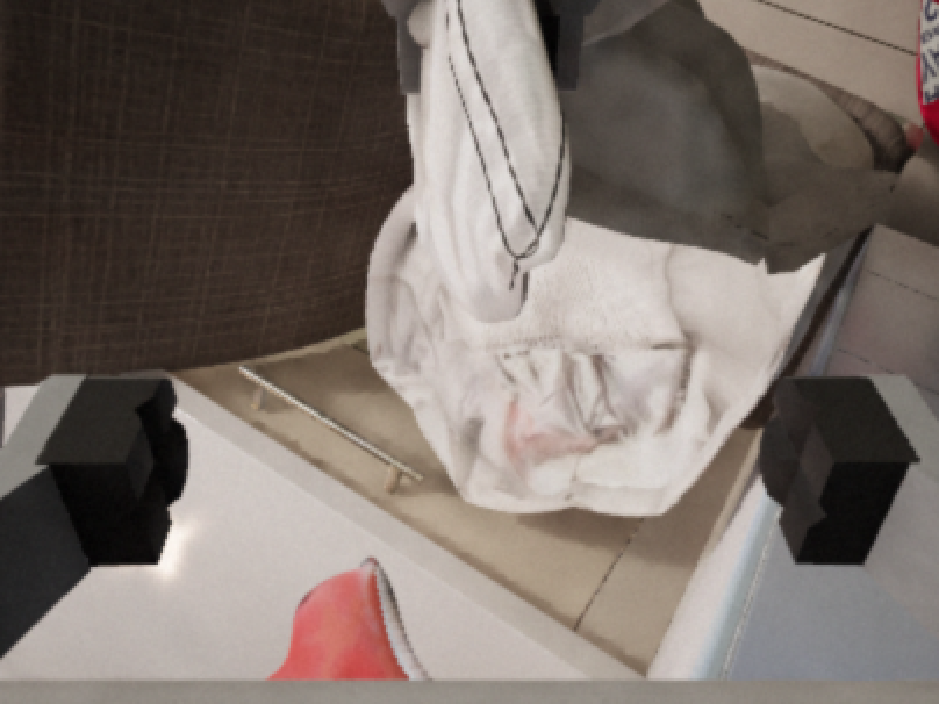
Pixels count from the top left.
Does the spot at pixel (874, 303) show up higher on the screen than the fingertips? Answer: yes
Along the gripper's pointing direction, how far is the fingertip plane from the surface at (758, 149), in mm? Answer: 214 mm
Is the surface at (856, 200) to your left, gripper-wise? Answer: no
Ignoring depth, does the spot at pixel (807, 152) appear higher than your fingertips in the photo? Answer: yes
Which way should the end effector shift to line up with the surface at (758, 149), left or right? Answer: right
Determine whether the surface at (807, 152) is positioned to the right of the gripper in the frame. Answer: yes
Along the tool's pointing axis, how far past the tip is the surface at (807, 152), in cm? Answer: 28.6 cm
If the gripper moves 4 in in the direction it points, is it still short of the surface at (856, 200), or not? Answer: yes
